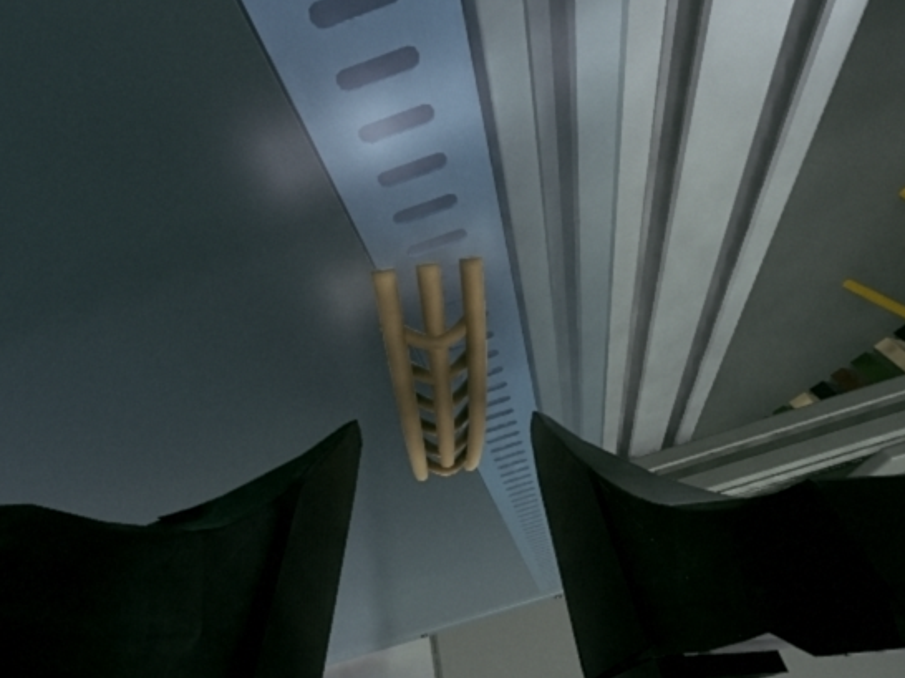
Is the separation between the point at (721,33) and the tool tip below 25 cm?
Yes

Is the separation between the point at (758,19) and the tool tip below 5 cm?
No

